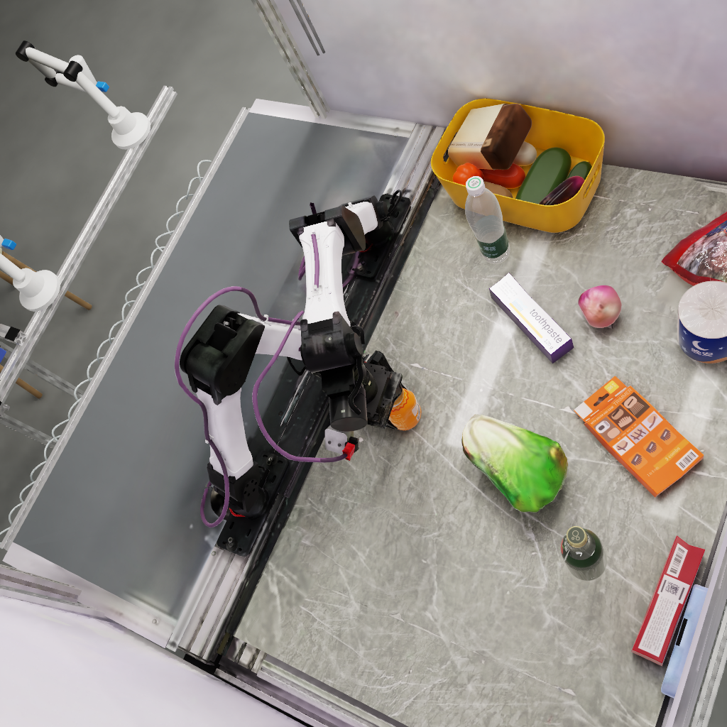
From where this photo was taken, how far away is the green leafy vegetable at (504, 461)?
=> The camera is 1.38m from the green leafy vegetable at (504, 461).
Which one is less deep in the scene, the clear bottle at (494, 242) or the long red box at (663, 596)?
=> The long red box is nearer the lens.
Estimate how far from the lens pixel (28, 667) is.
=> It's roughly 0.98m from the lens.
Find the distance between the orange box at (666, 449) and the camera.
=> Close to 1.38m.
